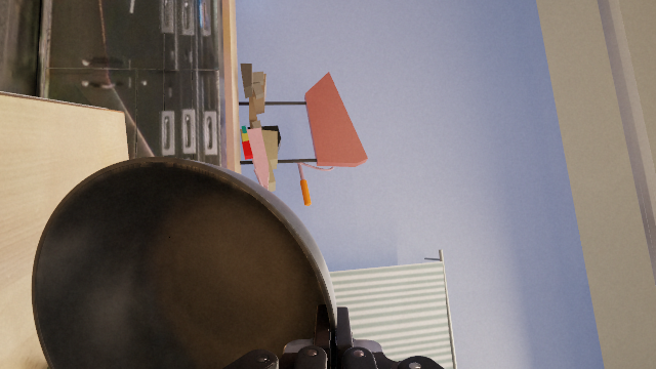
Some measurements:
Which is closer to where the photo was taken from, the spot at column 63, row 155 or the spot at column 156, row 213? spot at column 156, row 213
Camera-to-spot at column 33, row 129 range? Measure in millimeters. 265
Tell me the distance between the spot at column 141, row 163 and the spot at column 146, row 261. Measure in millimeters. 101
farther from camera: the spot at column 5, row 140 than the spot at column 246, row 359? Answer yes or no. Yes
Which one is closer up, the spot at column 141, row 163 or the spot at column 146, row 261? spot at column 141, row 163
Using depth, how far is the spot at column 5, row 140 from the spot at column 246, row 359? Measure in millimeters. 227
